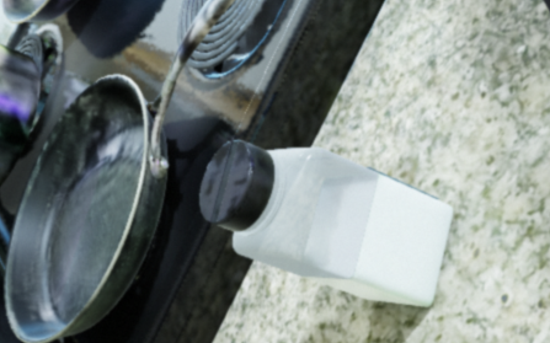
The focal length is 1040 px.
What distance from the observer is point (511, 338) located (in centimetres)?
66.3

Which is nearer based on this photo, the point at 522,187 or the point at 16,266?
the point at 522,187

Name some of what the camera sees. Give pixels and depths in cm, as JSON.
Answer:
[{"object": "black frying pan", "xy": [106, 242], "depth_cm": 101.1}]

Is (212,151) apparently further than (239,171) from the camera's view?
Yes

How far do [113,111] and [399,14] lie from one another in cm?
34.6

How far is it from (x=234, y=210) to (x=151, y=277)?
1.070 ft

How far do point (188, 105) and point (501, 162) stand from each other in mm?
380

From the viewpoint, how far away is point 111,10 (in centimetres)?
125.8

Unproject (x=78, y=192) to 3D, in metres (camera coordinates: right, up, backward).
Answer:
(-0.210, -0.022, -1.107)

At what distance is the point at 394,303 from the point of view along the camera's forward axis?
76.1cm

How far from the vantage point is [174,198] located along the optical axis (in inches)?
38.32

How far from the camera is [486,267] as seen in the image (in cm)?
70.0

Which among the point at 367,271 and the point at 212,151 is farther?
the point at 212,151

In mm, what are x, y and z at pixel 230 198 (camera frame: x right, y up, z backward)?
(-28, -17, -659)

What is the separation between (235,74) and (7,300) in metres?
0.342

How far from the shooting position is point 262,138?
89.1cm

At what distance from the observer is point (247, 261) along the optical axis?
3.038 ft

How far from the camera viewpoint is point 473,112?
76.1 cm
